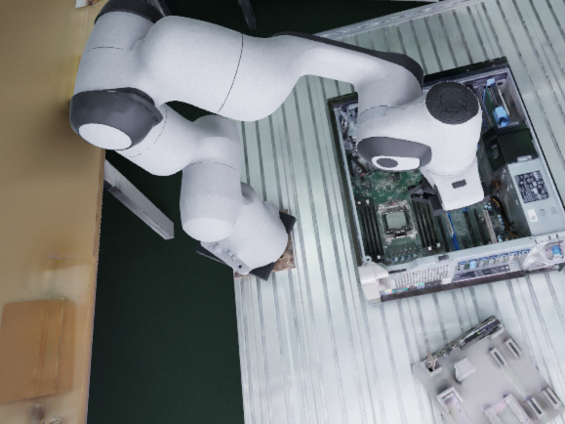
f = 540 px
**Question:** Between the brown rectangular slab near [22, 354] and the gpu near [485, 328], what's closest to the camera?
[A] the gpu [B] the brown rectangular slab
**Answer:** [A]

**Question:** The spot at pixel [241, 216] and the spot at pixel [420, 61]: which is further from the camera?
[A] the spot at pixel [241, 216] [B] the spot at pixel [420, 61]
**Answer:** [B]

**Question:** Find the depth of the spot at pixel [296, 314].
[A] 2.62 m [B] 1.27 m
**Answer:** [B]

